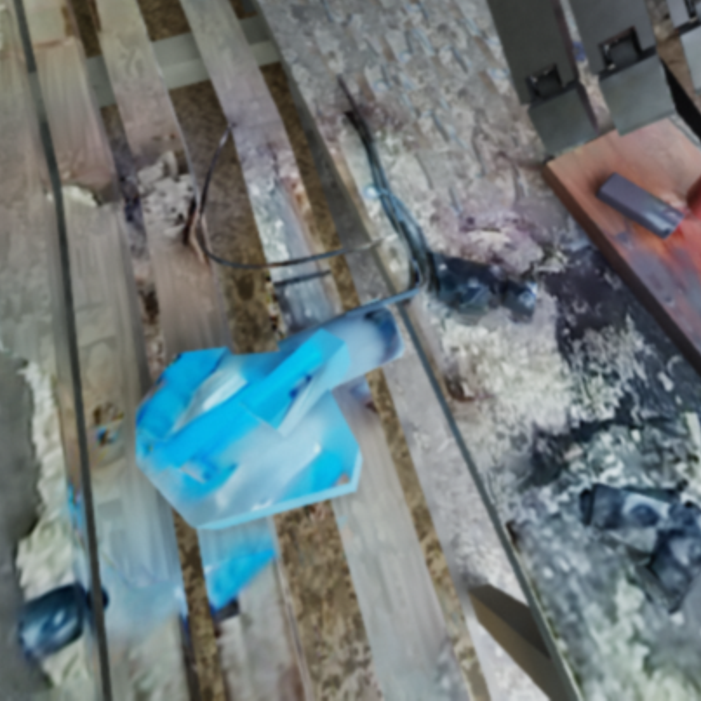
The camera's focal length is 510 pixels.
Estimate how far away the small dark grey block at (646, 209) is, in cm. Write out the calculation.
Actual size ~ 8.3 cm
Opposite edges: (603, 183), (675, 227)
Size in the image = sqrt((675 - 603)**2 + (227 - 183)**2) = 84 px
Depth = focal length * actual size / size in the image = 510 * 8.3 / 84 = 50.4 cm
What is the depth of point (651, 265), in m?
0.514
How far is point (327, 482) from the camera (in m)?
0.432
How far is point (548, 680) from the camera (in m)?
0.564
